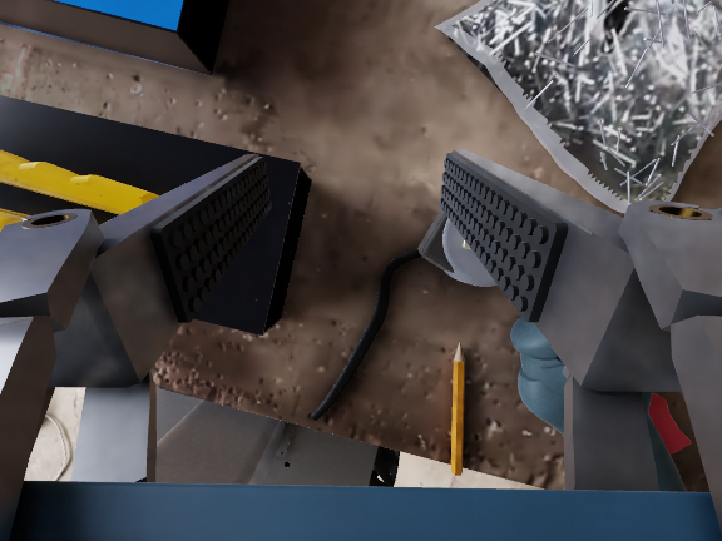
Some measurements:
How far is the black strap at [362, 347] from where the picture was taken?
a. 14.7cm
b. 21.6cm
b
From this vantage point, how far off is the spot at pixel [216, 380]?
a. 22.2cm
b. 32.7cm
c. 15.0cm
a
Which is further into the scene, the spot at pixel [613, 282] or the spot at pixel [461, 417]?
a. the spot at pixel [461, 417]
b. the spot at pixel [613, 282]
a
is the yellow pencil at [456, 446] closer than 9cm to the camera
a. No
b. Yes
a
